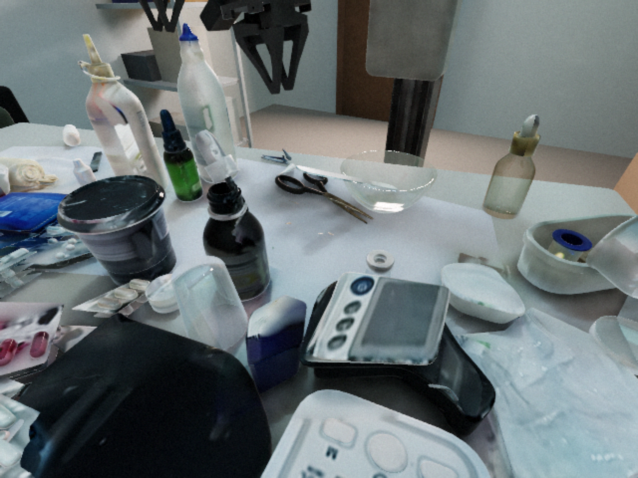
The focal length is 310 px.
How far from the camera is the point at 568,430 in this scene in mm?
186

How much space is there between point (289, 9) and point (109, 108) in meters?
0.242

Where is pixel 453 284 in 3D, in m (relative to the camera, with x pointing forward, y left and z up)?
(0.260, -0.113, -0.038)

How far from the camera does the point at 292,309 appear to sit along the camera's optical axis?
229 mm

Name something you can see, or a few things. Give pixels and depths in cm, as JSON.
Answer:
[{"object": "clear plastic cup", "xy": [203, 299], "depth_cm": 20.9}, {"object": "green dropper bottle", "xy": [180, 179], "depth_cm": 39.2}]

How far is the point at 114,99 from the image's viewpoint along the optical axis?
353mm

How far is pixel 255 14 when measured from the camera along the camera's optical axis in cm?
40.5

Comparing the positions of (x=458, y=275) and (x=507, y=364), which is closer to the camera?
(x=507, y=364)

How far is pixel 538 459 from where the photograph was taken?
176 millimetres

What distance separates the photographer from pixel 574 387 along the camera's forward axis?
0.206 m

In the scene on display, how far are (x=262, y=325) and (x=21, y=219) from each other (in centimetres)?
31.2

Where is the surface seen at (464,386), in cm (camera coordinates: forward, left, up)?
(18.7, -8.8, -9.0)

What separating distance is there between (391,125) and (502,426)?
0.779 meters

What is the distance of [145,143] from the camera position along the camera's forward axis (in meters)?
0.391

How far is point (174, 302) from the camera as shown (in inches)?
10.46

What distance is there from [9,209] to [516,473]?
509 millimetres

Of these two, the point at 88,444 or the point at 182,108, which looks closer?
the point at 88,444

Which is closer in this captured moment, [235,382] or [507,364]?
[235,382]
